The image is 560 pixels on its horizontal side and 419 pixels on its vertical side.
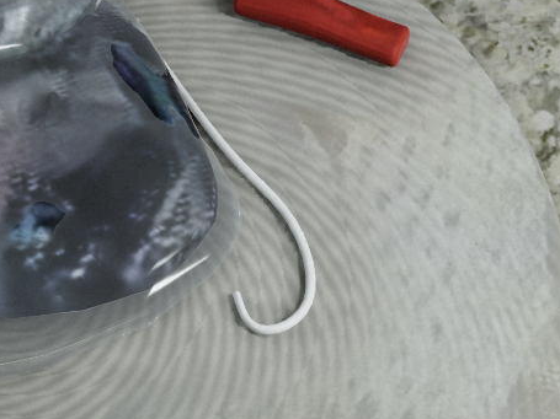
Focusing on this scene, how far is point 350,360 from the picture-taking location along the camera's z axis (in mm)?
791

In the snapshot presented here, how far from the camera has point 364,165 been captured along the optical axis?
0.848 meters

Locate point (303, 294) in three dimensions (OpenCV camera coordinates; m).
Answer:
(0.009, 0.034, 0.809)

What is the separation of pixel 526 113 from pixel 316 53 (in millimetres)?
93

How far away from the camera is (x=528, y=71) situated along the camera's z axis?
2.902ft

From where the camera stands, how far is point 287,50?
0.885 meters

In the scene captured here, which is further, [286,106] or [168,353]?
[286,106]

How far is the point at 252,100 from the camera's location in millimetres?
868

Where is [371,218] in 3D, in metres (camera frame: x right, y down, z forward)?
(0.037, 0.003, 0.831)

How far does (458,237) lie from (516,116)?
0.073 metres

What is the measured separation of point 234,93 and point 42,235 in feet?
0.381

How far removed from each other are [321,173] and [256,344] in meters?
0.088

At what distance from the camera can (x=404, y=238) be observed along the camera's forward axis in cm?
82.5

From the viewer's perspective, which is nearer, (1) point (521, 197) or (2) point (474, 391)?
(2) point (474, 391)

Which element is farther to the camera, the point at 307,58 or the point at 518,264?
the point at 307,58

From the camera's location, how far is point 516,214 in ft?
2.733

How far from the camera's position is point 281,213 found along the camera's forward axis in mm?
830
